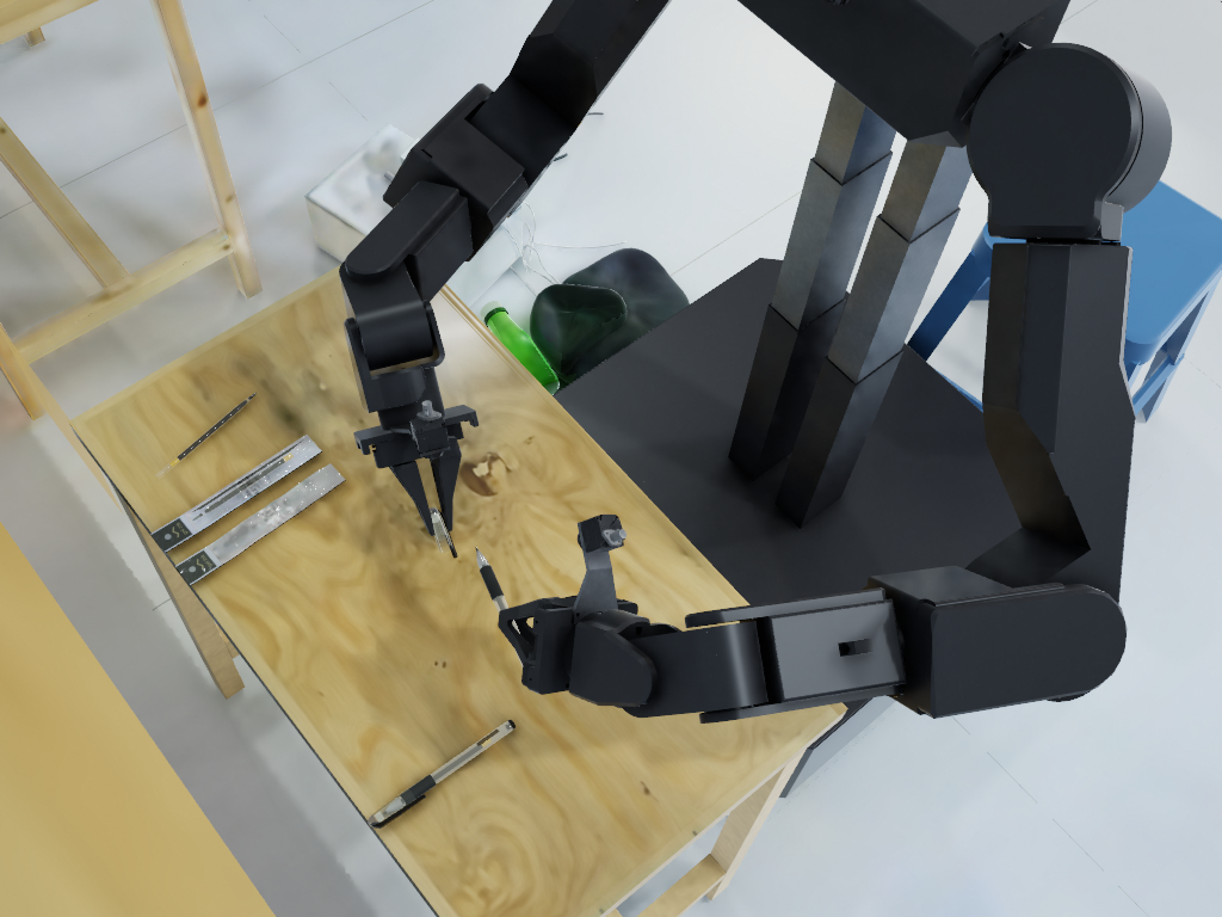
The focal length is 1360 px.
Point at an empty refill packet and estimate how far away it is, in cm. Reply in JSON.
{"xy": [229, 551], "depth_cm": 125.9}
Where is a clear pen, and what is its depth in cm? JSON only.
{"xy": [451, 764], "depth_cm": 116.3}
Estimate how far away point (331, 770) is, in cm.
116.4
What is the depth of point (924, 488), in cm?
187.9
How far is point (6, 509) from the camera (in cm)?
204.3
